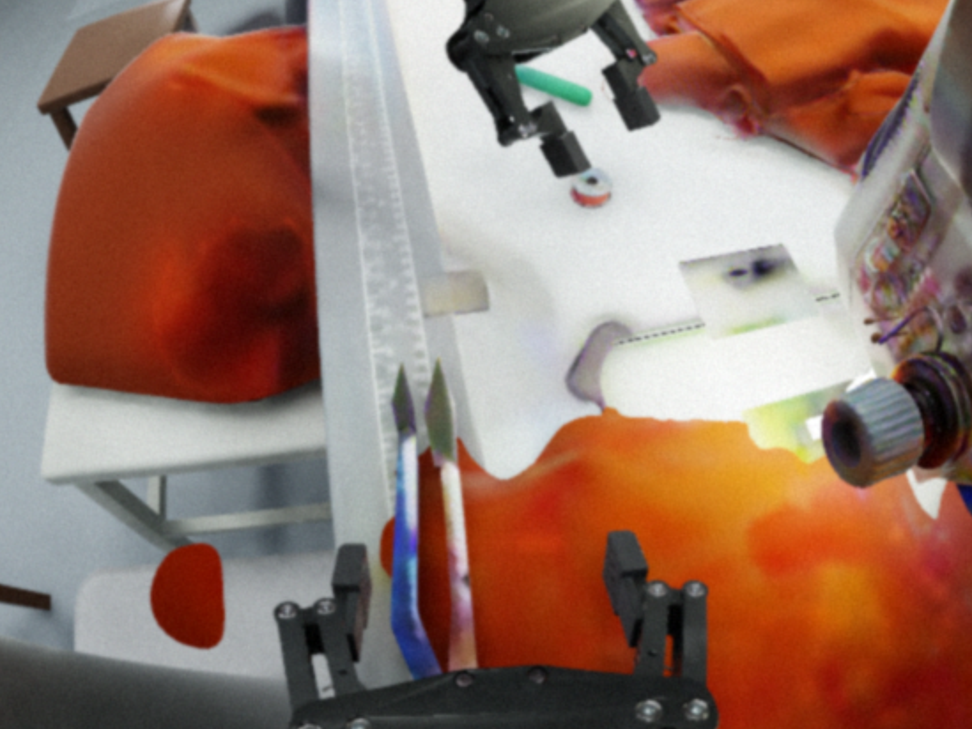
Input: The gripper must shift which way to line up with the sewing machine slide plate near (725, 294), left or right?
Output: Right
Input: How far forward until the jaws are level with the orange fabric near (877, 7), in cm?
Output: About 19.7 cm
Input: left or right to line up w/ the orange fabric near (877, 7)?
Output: Right
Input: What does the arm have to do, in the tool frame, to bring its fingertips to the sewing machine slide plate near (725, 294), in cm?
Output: Right by 11.8 cm / up by 4.8 cm / forward by 11.8 cm
